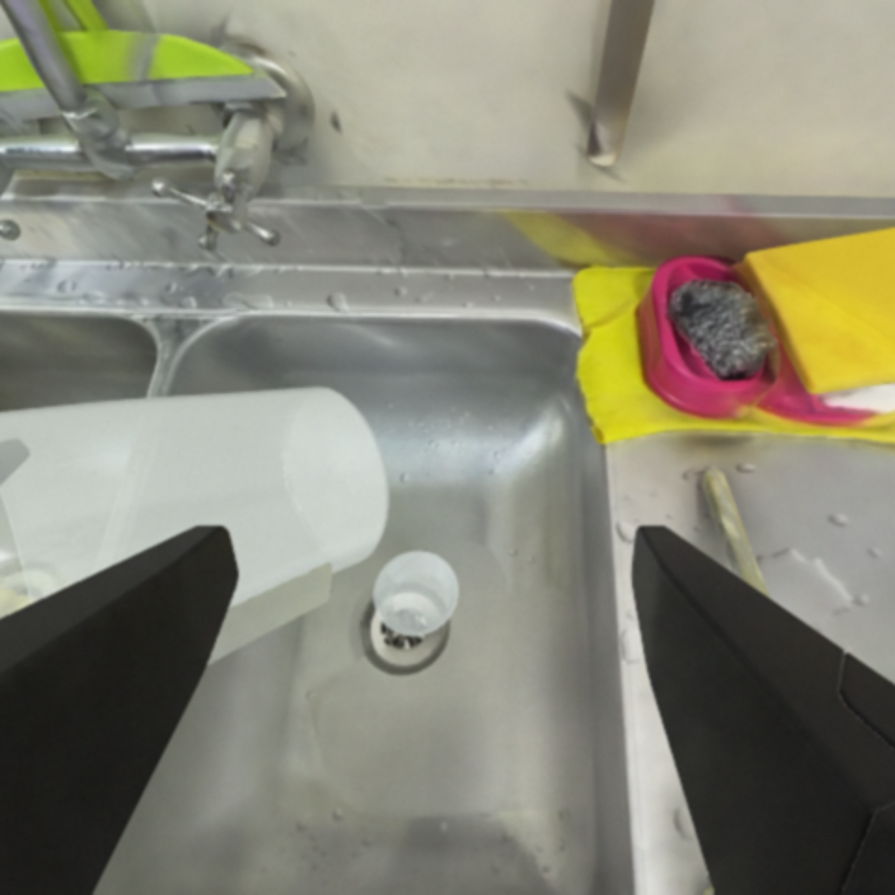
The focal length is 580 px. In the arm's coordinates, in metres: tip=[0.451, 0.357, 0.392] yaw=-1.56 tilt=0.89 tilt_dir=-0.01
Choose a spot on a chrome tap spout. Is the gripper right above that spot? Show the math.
Chrome tap spout: pixel (53, 71)
Where the gripper would land: (480, 698)
Error right in the image ≈ -0.220 m
Error up in the image ≈ 0.280 m
Image right, in the arm's axes = (cos(yaw), sin(yaw)) = (cos(-1.56), sin(-1.56)) = (0.011, -1.000)
Image up, in the arm's axes = (-sin(yaw), cos(yaw)) = (1.000, 0.011)
Move = error right * image right + error up * image up = -0.220 * (0.011, -1.000) + 0.280 * (1.000, 0.011) = (0.278, 0.223) m
New position = tip + move = (0.451, 0.357) + (0.278, 0.223) = (0.729, 0.580) m
Distance to move = sqrt(0.278^2 + 0.223^2) = 0.356 m
Lined up (within 0.02 m)? 0.356 >= 0.02, so no
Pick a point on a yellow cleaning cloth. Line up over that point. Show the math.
Yellow cleaning cloth: pixel (618, 357)
Where the gripper would land: (480, 698)
Error right in the image ≈ 0.099 m
Error up in the image ≈ 0.225 m
Image right, in the arm's axes = (cos(yaw), sin(yaw)) = (cos(-1.56), sin(-1.56)) = (0.011, -1.000)
Image up, in the arm's axes = (-sin(yaw), cos(yaw)) = (1.000, 0.011)
Move = error right * image right + error up * image up = 0.099 * (0.011, -1.000) + 0.225 * (1.000, 0.011) = (0.226, -0.097) m
New position = tip + move = (0.451, 0.357) + (0.226, -0.097) = (0.677, 0.260) m
Distance to move = sqrt(0.226^2 + (-0.097)^2) = 0.246 m
Already lined up (within 0.02 m)? 0.246 >= 0.02, so no
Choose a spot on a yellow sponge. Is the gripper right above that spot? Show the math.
Yellow sponge: pixel (826, 314)
Where the gripper would land: (480, 698)
Error right in the image ≈ 0.230 m
Error up in the image ≈ 0.228 m
Image right, in the arm's axes = (cos(yaw), sin(yaw)) = (cos(-1.56), sin(-1.56)) = (0.011, -1.000)
Image up, in the arm's axes = (-sin(yaw), cos(yaw)) = (1.000, 0.011)
Move = error right * image right + error up * image up = 0.230 * (0.011, -1.000) + 0.228 * (1.000, 0.011) = (0.231, -0.227) m
New position = tip + move = (0.451, 0.357) + (0.231, -0.227) = (0.682, 0.130) m
Distance to move = sqrt(0.231^2 + (-0.227)^2) = 0.324 m
Lined up (within 0.02 m)? 0.324 >= 0.02, so no
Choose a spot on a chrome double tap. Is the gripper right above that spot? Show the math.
Chrome double tap: pixel (71, 150)
Where the gripper would land: (480, 698)
Error right in the image ≈ -0.240 m
Error up in the image ≈ 0.281 m
Image right, in the arm's axes = (cos(yaw), sin(yaw)) = (cos(-1.56), sin(-1.56)) = (0.011, -1.000)
Image up, in the arm's axes = (-sin(yaw), cos(yaw)) = (1.000, 0.011)
Move = error right * image right + error up * image up = -0.240 * (0.011, -1.000) + 0.281 * (1.000, 0.011) = (0.278, 0.243) m
New position = tip + move = (0.451, 0.357) + (0.278, 0.243) = (0.729, 0.600) m
Distance to move = sqrt(0.278^2 + 0.243^2) = 0.369 m
Lined up (within 0.02 m)? 0.369 >= 0.02, so no
